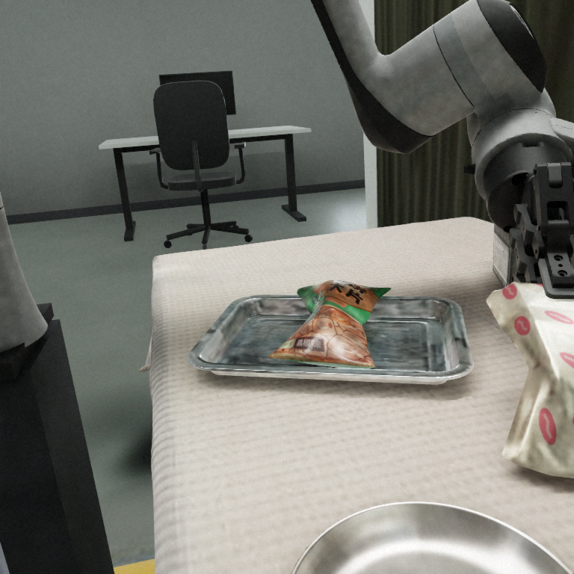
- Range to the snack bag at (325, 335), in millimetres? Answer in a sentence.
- The camera sees the snack bag at (325, 335) at a depth of 496 mm.
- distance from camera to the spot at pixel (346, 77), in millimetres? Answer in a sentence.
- Seen from the camera, the spot at pixel (346, 77) lies at a depth of 564 mm.
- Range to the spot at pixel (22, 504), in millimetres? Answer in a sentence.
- The camera's distance to the spot at pixel (22, 504) comes out to 590 mm.
